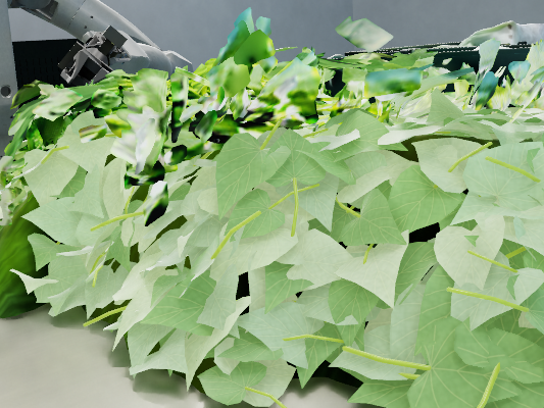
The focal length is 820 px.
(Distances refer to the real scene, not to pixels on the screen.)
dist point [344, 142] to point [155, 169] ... 17.7cm.
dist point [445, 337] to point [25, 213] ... 59.3cm.
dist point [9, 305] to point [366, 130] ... 44.9cm.
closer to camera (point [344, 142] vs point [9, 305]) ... Point [344, 142].
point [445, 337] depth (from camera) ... 61.0cm.
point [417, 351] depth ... 62.2cm.
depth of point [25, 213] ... 100.6cm.
